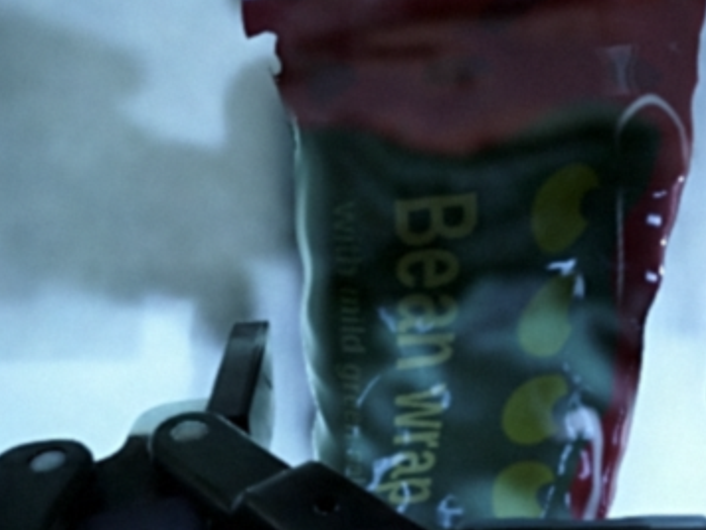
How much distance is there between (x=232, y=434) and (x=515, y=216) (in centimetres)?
6.2

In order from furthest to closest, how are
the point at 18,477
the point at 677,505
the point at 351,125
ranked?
the point at 677,505, the point at 351,125, the point at 18,477

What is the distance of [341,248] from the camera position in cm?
14.6

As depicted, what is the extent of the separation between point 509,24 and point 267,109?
4.6cm

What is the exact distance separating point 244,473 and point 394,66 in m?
0.076

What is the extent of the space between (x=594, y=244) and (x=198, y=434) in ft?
0.239

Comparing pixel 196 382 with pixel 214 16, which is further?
pixel 196 382

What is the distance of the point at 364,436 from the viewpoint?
16.0 centimetres

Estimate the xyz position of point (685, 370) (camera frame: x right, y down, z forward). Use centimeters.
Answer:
(7.4, 2.4, 17.7)

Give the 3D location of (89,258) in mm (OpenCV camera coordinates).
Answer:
(-54, -1, 158)

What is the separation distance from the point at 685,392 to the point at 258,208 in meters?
0.105

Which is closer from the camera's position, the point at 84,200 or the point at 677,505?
the point at 84,200

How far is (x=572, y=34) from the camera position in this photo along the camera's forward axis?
13.2cm

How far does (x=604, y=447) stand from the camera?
153mm

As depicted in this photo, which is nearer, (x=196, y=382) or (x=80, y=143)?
(x=80, y=143)

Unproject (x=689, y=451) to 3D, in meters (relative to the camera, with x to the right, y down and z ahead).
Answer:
(0.079, 0.044, 0.187)

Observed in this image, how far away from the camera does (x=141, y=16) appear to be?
0.139m

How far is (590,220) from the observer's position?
0.438 feet

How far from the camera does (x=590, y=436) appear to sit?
15.2 cm

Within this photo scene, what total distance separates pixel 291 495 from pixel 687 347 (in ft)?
0.386

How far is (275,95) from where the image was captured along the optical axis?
0.146 metres

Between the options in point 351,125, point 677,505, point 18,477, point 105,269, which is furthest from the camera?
point 677,505

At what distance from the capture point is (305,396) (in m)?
0.175
